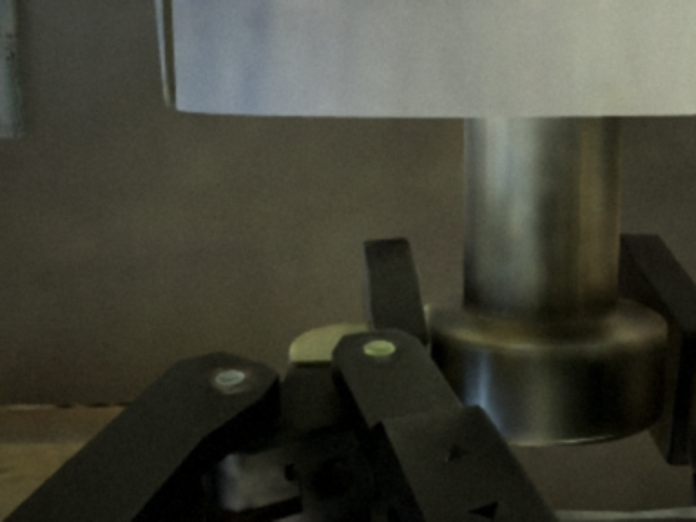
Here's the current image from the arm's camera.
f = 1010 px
(1) Kindly provide the distance between the point at (89, 35) and the point at (454, 323). I need it in m. Tell me briefly.
Solution: Going straight from the point at (89, 35) to the point at (454, 323) covers 0.408m.
(2) How far is the point at (222, 111) from me, looking through this camera, in m? Tell me briefly.
Solution: The z-distance from the camera to the point at (222, 111) is 0.113m.
(3) Can you tell if the point at (89, 35) is closer to the camera than the point at (466, 289)? (Y/N)
Solution: N
